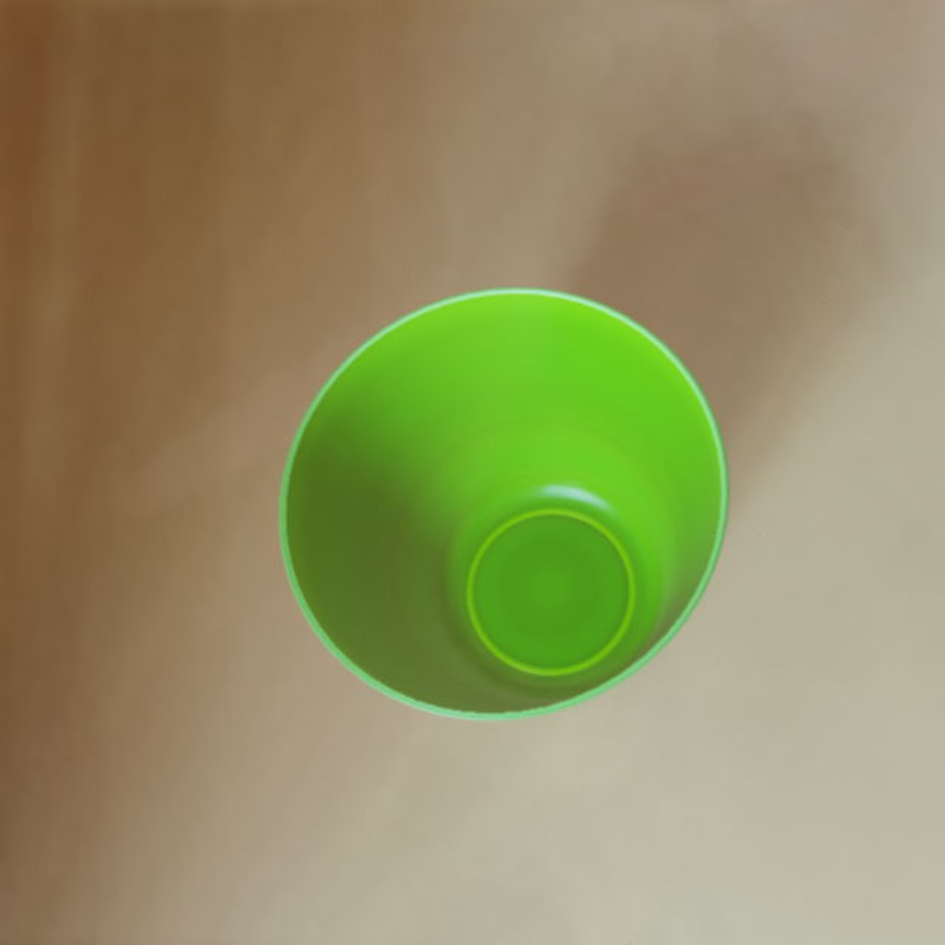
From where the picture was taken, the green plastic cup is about 20.8 centimeters away.
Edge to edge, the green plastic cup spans 8.0 centimeters.
